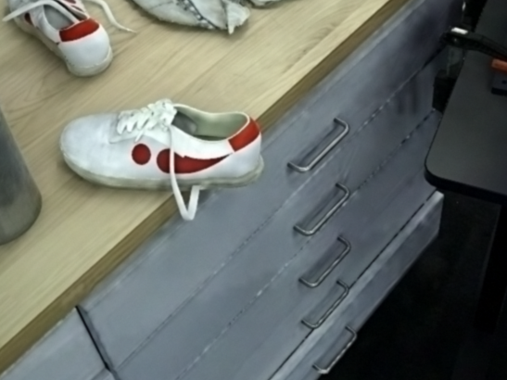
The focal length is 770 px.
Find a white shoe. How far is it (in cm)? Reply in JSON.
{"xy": [141, 160], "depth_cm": 84.3}
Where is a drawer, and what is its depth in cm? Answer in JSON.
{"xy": [192, 337], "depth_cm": 104.0}
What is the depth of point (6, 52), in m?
1.06
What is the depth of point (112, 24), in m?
1.07
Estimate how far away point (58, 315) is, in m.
0.80
